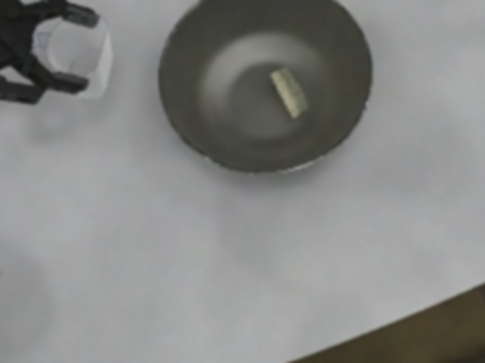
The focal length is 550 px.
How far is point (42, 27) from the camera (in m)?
0.66
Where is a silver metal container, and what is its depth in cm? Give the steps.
Location: (203, 47)
Edge pixels: (158, 76), (373, 76)
Apparent size = 373 − 158 = 215 px
Real size ≈ 22.0 cm
Distance from the camera = focal length × real size ÷ apparent size = 550 × 22.0 ÷ 215 = 56.3 cm
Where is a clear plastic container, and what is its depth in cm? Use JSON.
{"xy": [79, 45], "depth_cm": 58.0}
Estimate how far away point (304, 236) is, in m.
0.60
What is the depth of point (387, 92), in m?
0.63
